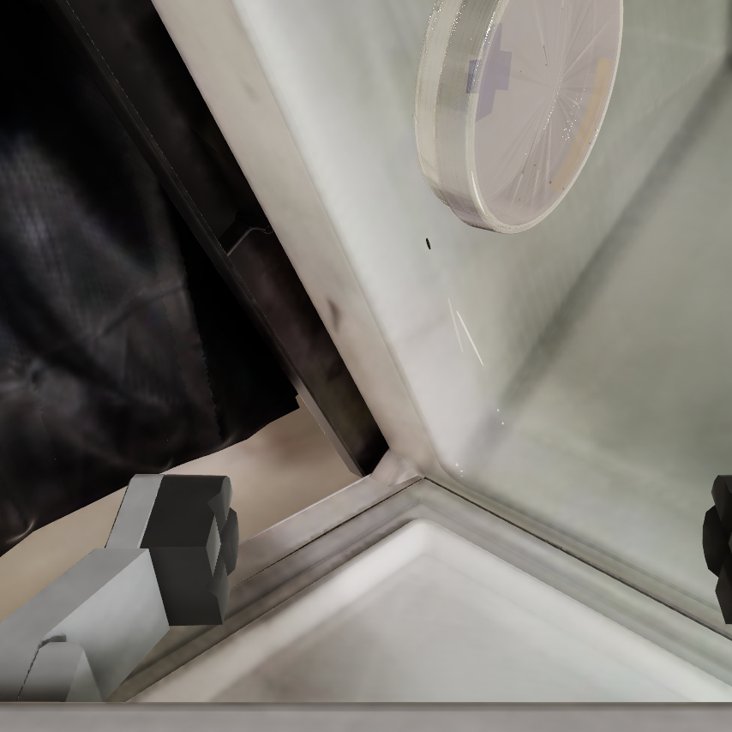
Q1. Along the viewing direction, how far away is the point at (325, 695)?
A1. From the viewpoint of this photo, the point at (325, 695) is 277 mm away.

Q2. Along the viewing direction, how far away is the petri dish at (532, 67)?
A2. From the viewpoint of this photo, the petri dish at (532, 67) is 269 mm away.

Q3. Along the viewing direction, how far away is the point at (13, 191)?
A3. From the viewpoint of this photo, the point at (13, 191) is 266 mm away.

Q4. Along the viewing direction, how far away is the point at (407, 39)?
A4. From the viewpoint of this photo, the point at (407, 39) is 250 mm away.

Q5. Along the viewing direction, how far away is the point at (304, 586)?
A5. From the viewpoint of this photo, the point at (304, 586) is 320 mm away.

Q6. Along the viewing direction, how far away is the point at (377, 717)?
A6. From the viewpoint of this photo, the point at (377, 717) is 100 mm away.

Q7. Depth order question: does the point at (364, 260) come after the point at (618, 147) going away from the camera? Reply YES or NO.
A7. NO

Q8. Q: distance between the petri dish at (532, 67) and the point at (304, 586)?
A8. The estimated distance from the point at (304, 586) to the petri dish at (532, 67) is 185 mm.

